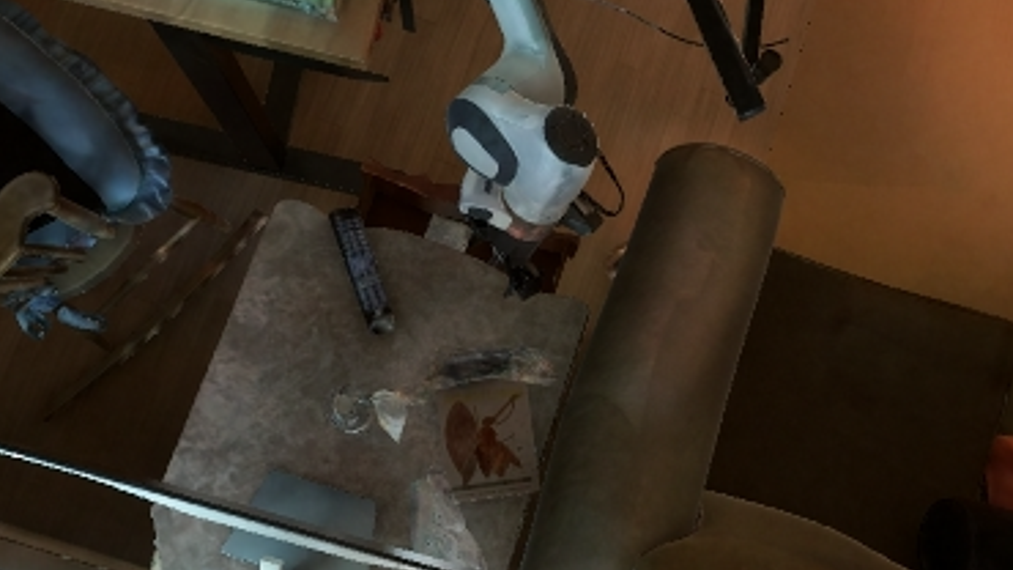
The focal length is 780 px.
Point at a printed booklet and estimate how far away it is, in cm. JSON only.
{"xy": [469, 428], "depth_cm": 128.4}
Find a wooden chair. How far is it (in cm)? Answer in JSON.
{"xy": [34, 198], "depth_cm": 110.6}
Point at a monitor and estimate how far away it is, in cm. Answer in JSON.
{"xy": [280, 535], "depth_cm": 99.3}
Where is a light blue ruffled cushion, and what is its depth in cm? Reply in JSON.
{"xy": [72, 124], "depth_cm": 133.5}
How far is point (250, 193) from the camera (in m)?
1.82
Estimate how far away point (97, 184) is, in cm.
133.3
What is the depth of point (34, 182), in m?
1.10
